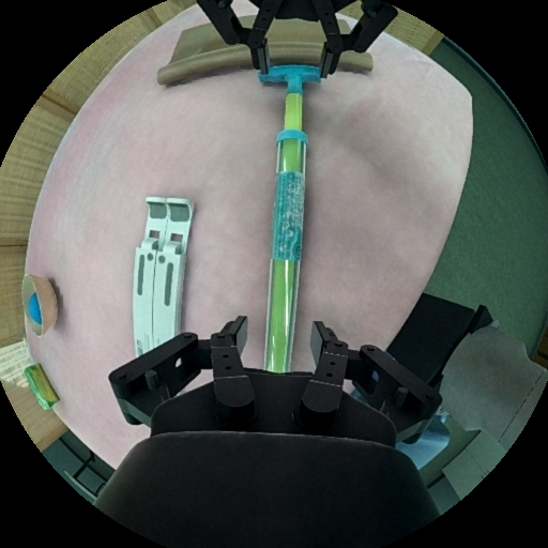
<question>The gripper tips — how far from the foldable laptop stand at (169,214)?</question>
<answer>0.164 metres</answer>
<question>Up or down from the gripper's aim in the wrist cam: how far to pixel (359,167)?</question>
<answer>up by 0.151 metres</answer>
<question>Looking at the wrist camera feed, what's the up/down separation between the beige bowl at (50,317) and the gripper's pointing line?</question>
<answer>down by 0.035 metres</answer>
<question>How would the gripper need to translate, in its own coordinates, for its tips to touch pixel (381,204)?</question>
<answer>right by 0.108 metres, then up by 0.112 metres, then forward by 0.057 metres</answer>
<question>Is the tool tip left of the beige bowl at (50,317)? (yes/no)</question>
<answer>no</answer>
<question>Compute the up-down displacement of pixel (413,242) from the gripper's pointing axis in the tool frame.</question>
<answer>up by 0.074 metres</answer>
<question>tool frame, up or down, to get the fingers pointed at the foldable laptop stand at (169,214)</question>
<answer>up</answer>
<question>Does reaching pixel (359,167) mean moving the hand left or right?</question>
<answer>right</answer>
